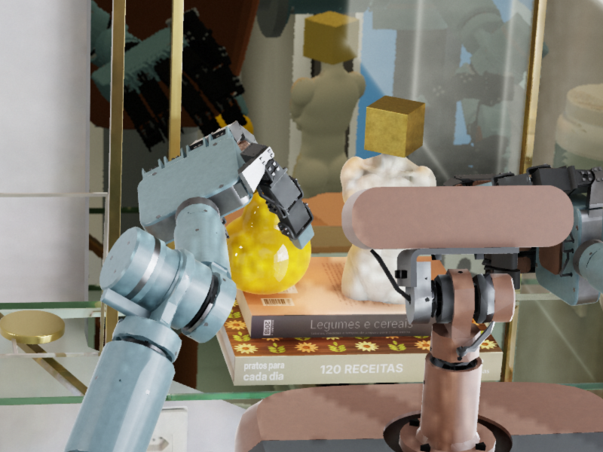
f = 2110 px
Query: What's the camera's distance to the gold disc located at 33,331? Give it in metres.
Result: 2.15
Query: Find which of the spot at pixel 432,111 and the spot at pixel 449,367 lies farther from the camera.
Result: spot at pixel 432,111
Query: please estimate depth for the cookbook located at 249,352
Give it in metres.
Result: 2.09
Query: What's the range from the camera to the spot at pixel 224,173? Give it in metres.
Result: 2.01
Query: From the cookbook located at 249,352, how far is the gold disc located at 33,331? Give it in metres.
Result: 0.23
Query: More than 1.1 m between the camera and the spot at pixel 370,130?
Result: Yes.
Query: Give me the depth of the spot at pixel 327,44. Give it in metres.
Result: 2.23
